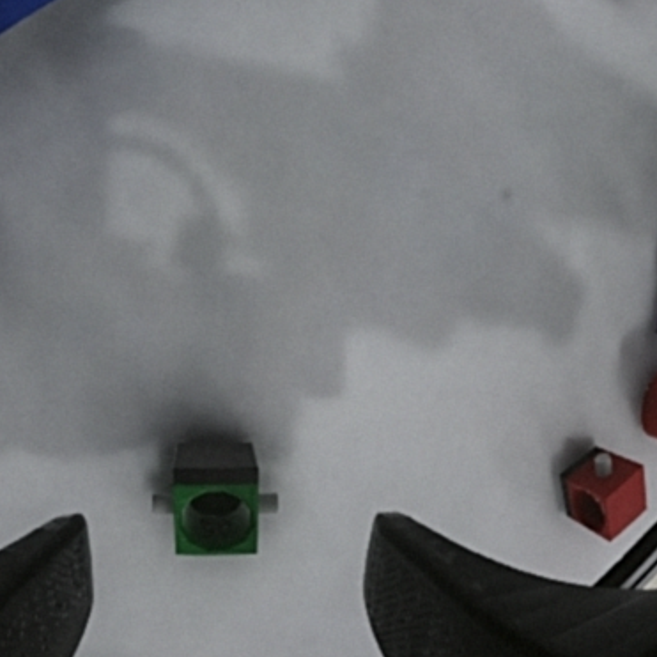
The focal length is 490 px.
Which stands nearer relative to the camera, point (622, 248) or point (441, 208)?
point (441, 208)

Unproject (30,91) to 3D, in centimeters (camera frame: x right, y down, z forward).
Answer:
(-8.9, -6.9, 11.6)

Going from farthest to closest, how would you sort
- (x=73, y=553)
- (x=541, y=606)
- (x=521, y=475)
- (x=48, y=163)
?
(x=521, y=475)
(x=48, y=163)
(x=73, y=553)
(x=541, y=606)

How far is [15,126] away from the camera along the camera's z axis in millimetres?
116

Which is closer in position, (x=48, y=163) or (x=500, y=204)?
(x=48, y=163)

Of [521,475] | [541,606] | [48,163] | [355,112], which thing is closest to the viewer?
[541,606]

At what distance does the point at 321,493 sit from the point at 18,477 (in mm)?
94

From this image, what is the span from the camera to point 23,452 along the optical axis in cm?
12.8

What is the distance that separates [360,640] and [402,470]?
0.07 metres

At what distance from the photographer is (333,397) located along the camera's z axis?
148 mm

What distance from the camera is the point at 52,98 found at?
11.8cm

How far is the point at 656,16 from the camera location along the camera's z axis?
173mm

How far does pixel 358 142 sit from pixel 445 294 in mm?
54

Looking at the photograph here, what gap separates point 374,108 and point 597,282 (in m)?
0.11

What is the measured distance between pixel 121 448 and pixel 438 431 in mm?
98

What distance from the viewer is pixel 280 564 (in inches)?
5.96

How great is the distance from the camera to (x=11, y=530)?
130 mm

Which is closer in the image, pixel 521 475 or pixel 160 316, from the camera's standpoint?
pixel 160 316

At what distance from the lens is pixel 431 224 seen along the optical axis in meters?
0.15

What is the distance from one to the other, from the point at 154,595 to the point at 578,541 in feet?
0.54

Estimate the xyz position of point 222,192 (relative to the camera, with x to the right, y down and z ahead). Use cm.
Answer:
(-3.0, -3.9, 13.4)

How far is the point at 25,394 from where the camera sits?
4.98 inches

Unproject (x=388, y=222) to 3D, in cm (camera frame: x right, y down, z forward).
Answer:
(1.9, -3.1, 14.6)
